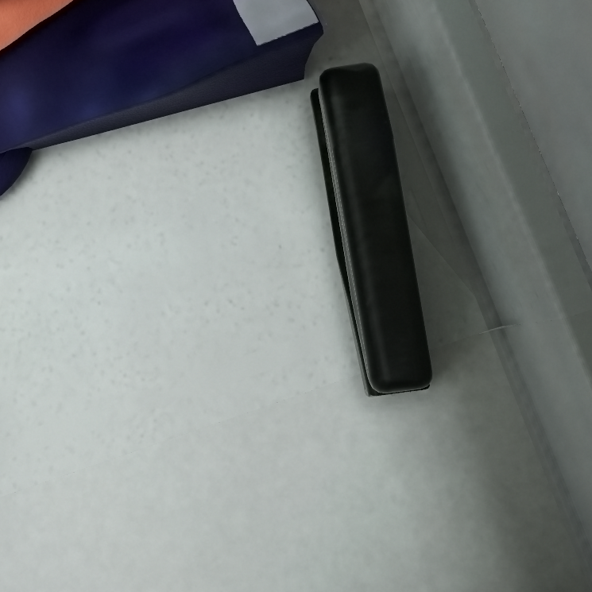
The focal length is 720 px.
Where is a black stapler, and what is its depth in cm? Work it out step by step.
Location: (351, 142)
Opposite edges: (343, 66), (398, 393)
Span in the image = sqrt((398 - 343)**2 + (393 - 66)**2) = 332 px
Actual span ~ 14.8 cm
Depth = focal length * actual span / span in the image = 720 * 14.8 / 332 = 32.1 cm
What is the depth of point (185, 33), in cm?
33.8
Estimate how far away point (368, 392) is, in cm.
34.3
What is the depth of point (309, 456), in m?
0.35
